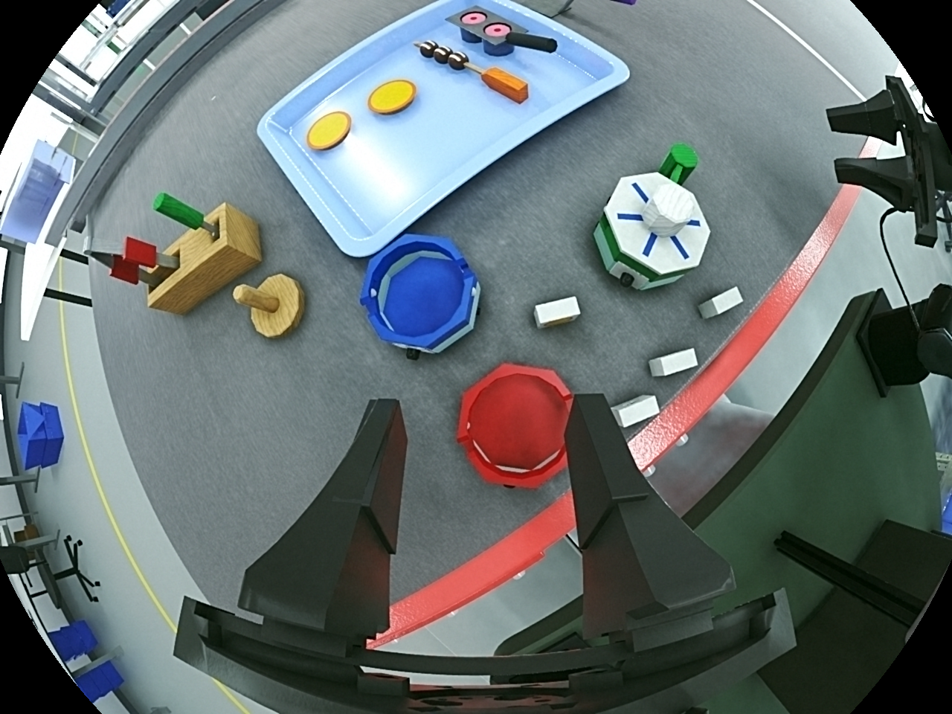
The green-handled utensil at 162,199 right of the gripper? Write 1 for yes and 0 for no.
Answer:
0
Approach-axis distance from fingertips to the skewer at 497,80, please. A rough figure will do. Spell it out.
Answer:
Thirty-one centimetres.
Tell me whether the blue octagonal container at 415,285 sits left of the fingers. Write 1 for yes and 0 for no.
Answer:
1
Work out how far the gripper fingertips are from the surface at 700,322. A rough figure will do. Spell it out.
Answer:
Twenty-four centimetres.
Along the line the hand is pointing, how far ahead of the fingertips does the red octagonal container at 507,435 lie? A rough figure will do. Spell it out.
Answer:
Seven centimetres.
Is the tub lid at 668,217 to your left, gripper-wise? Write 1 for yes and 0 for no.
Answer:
0
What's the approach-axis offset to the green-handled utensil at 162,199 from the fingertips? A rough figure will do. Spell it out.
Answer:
Fifteen centimetres.
